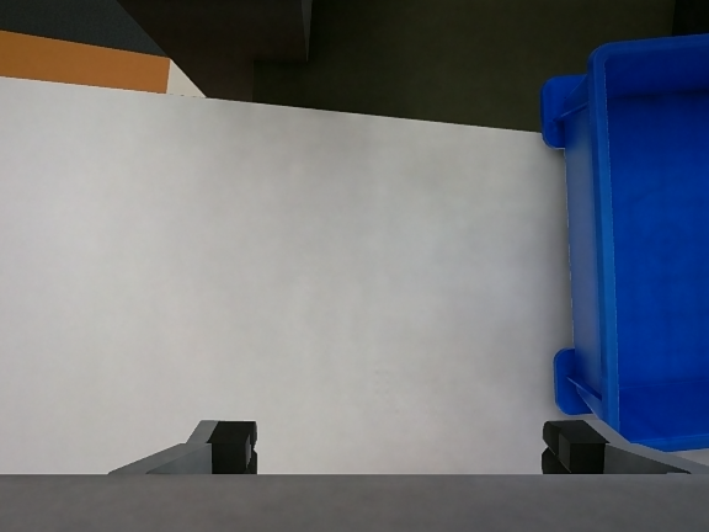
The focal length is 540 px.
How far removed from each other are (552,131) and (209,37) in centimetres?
29.9

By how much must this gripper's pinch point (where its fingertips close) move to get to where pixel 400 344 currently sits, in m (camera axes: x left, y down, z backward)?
(-0.020, 0.006, -0.233)

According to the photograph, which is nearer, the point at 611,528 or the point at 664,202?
the point at 611,528

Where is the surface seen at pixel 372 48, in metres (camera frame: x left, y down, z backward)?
(-0.017, -0.214, -0.533)

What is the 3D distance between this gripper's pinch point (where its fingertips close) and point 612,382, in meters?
0.21

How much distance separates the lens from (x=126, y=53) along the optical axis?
108.6cm

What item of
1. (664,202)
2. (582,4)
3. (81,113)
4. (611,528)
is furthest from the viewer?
(582,4)

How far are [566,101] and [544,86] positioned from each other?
18mm

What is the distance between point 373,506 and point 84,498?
46 mm

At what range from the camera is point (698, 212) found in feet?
1.26

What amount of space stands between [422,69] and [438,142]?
0.651 feet

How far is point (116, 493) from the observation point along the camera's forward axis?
0.09 metres

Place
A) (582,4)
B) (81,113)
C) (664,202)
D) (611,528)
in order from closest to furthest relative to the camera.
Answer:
(611,528) → (81,113) → (664,202) → (582,4)

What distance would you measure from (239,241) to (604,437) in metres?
0.28

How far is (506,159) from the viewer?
14.82 inches

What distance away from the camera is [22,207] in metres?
0.36

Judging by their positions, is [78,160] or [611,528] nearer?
[611,528]

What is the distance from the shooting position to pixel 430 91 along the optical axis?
1.772ft

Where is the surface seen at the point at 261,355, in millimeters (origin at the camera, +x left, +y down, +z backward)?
(65, 62, -377)

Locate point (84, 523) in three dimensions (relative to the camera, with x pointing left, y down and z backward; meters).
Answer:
(0.040, 0.038, -0.079)

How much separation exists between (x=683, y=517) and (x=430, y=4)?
21.20 inches

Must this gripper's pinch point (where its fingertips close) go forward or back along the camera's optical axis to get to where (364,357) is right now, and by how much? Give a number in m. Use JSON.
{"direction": "forward", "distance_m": 0.232}

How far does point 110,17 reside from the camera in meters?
1.08

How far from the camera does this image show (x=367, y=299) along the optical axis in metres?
0.38

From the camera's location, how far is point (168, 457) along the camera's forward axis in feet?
0.39

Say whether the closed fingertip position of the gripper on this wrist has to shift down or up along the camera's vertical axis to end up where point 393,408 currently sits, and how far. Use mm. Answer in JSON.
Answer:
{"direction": "down", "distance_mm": 52}

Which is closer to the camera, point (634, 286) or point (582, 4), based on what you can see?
point (634, 286)
